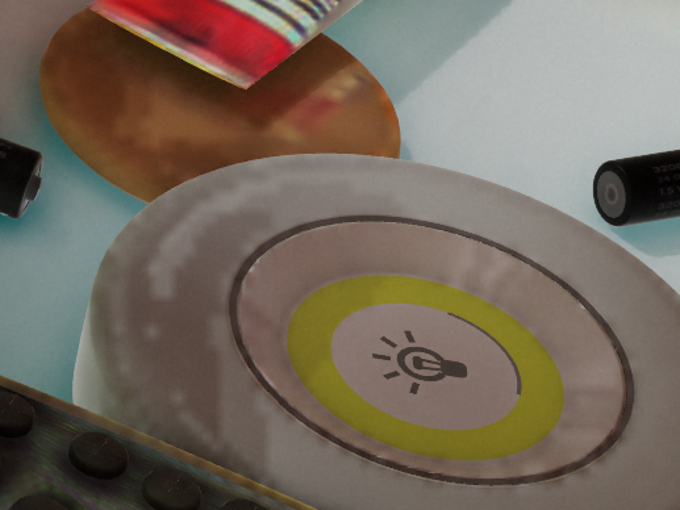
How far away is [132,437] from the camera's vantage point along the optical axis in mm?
499

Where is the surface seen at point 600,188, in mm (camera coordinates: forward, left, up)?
(618, -40, 10)

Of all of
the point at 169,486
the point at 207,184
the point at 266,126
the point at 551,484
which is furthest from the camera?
the point at 266,126

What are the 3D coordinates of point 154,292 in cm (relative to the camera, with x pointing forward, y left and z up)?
(53.8, 2.5, -0.5)

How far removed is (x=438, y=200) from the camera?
571mm

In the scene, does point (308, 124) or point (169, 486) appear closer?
point (169, 486)

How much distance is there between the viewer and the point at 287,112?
0.606 m

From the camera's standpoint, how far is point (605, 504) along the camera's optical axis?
52.6 centimetres

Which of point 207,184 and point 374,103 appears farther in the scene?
point 374,103

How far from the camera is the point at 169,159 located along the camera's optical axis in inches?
23.20

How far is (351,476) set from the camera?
0.518 meters

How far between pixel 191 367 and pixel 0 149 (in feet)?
0.213

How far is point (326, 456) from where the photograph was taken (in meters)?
0.520

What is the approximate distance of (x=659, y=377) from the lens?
1.807 feet

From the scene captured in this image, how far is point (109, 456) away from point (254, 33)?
132mm

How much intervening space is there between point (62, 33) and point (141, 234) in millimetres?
70
